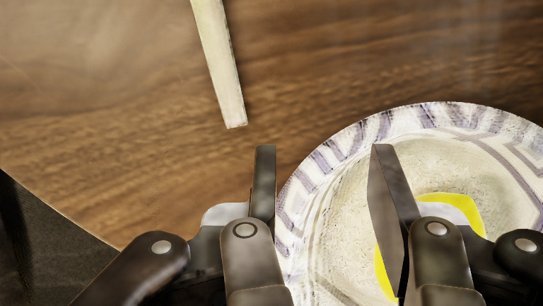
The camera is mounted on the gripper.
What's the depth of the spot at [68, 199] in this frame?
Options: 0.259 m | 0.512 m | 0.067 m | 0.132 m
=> 0.259 m
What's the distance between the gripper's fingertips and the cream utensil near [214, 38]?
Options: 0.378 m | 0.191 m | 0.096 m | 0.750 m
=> 0.096 m
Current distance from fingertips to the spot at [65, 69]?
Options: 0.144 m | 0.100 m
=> 0.144 m
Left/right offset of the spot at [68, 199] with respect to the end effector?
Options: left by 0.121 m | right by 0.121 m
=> left by 0.121 m
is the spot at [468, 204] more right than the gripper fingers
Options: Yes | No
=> Yes
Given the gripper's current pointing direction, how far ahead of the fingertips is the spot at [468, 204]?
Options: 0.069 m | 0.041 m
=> 0.041 m
